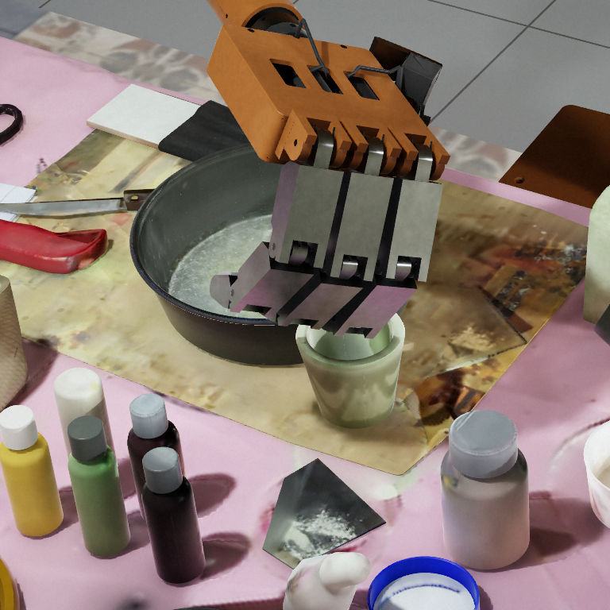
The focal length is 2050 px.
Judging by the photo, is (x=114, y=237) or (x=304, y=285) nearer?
(x=304, y=285)

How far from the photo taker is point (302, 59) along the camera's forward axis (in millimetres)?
1383

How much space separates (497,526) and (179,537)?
0.208 metres

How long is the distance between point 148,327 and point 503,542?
375 mm

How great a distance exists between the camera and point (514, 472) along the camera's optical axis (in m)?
1.324

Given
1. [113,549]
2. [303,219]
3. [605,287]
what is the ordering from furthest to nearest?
[605,287] → [113,549] → [303,219]

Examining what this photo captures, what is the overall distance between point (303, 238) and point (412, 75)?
0.181m

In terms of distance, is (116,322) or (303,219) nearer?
(303,219)

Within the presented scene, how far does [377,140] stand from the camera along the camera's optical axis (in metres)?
1.305

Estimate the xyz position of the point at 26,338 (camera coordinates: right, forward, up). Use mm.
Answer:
(-216, 1588, -26)

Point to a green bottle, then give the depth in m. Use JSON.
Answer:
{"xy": [96, 515], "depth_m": 1.372}

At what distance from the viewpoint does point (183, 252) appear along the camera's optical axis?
5.411ft

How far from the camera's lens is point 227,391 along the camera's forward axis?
4.987ft

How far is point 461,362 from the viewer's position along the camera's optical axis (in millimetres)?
1524

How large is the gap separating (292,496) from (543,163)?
3.376 feet

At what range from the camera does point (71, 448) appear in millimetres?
1346

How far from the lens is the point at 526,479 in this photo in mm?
1330

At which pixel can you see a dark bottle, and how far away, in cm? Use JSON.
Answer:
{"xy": [170, 539], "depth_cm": 134.5}

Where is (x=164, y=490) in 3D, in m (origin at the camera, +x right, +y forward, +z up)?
(-0.090, 1.323, -0.120)
